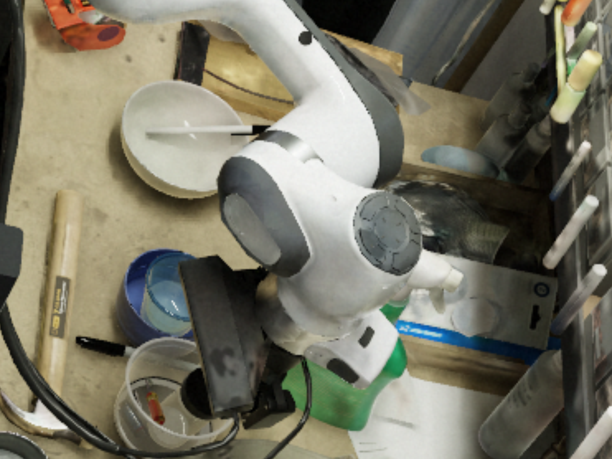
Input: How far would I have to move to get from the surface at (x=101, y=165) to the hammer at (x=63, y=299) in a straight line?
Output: roughly 0.20 m
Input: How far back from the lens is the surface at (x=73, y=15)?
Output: roughly 2.58 m
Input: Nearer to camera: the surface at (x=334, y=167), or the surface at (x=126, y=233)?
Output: the surface at (x=334, y=167)
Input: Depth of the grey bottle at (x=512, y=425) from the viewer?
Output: roughly 2.48 m
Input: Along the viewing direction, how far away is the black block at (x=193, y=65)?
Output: roughly 2.65 m
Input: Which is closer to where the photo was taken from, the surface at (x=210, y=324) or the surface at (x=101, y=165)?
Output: the surface at (x=210, y=324)
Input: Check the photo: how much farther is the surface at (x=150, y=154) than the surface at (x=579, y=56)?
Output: roughly 0.49 m
